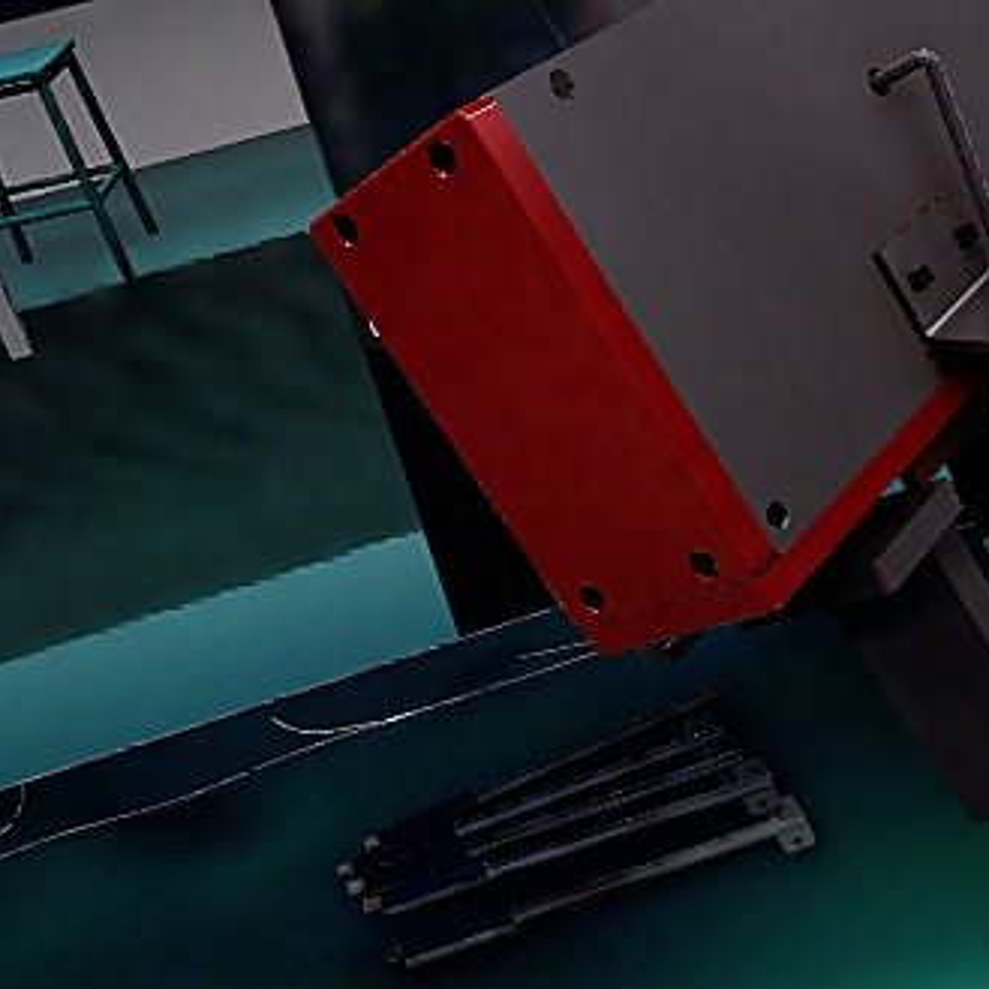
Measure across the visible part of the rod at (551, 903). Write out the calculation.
True span ≈ 9.7 cm
Endpoints: (385, 959), (805, 819)
Span in the image = √((805 - 385)² + (959 - 819)²) = 443 px
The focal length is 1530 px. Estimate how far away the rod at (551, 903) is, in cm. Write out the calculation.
Depth = focal length · true span / span in the image = 1530 · 9.7 / 443 = 33.5 cm
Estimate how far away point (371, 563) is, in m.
2.057
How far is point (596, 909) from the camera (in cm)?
33.9
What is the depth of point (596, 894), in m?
0.338
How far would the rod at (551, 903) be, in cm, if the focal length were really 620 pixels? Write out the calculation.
Depth = focal length · true span / span in the image = 620 · 9.7 / 443 = 13.6 cm
